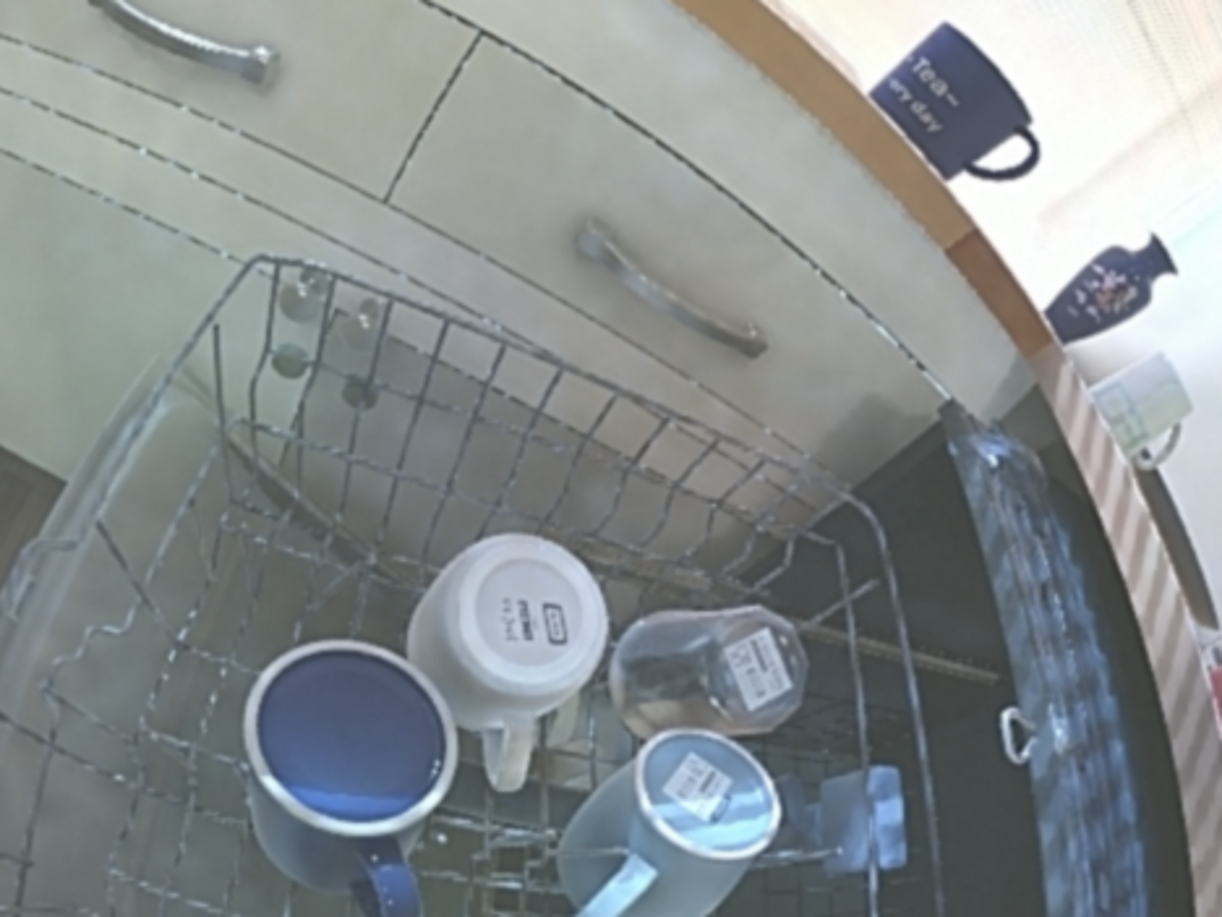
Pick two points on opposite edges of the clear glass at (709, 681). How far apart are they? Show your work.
True size ≈ 5.9 cm
Edges: (705, 611), (712, 731)
Size in the image = sqrt((712 - 705)^2 + (731 - 611)^2) = 120 px
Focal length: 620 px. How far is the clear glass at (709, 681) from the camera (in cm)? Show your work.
Distance from the camera = focal length * true size / size in the image = 620 * 5.9 / 120 = 30.5 cm
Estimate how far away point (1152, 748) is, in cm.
27.9
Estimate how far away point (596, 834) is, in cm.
26.1
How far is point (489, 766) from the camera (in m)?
0.31
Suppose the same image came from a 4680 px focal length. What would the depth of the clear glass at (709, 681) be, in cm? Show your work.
Distance from the camera = focal length * true size / size in the image = 4680 * 5.9 / 120 = 230.1 cm
